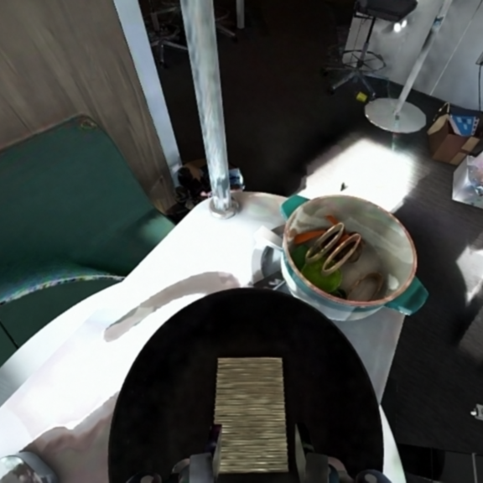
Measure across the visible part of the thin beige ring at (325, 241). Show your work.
Real size ≈ 5.8 cm
Edges: (305, 263), (343, 224)
Size in the image = √((343 - 305)² + (263 - 224)²) = 54 px
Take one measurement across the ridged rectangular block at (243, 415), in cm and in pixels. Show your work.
Real size ≈ 5.7 cm
Edges: (214, 417), (284, 413)
Size in the image = √((284 - 214)² + (417 - 413)²) = 70 px
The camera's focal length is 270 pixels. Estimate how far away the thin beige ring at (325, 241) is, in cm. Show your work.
Distance = focal length × real size / size in the image = 270 × 5.8 / 54 = 29.0 cm
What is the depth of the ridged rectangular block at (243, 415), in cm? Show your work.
Distance = focal length × real size / size in the image = 270 × 5.7 / 70 = 22.0 cm
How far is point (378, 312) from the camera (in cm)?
30.6
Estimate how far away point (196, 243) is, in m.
0.35
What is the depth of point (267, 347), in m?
0.25
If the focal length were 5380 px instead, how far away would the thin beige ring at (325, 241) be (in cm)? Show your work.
Distance = focal length × real size / size in the image = 5380 × 5.8 / 54 = 577.9 cm
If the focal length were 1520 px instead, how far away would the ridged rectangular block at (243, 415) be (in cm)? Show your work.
Distance = focal length × real size / size in the image = 1520 × 5.7 / 70 = 123.8 cm
